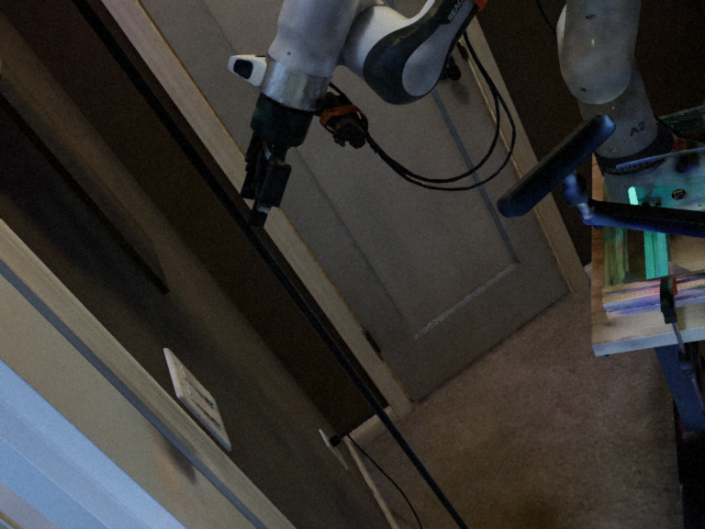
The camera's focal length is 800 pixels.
what depth is the black floor lamp near (264, 255) at
A) 1.90 meters B) 1.13 meters
B)
what depth is point (538, 423) at
A) 3.99 meters B) 2.20 meters
B)
what depth is point (244, 463) at
A) 0.66 meters B) 1.03 meters
B)
what depth is point (702, 58) at
A) 13.28 meters B) 7.38 meters C) 4.11 meters D) 2.28 meters
D)
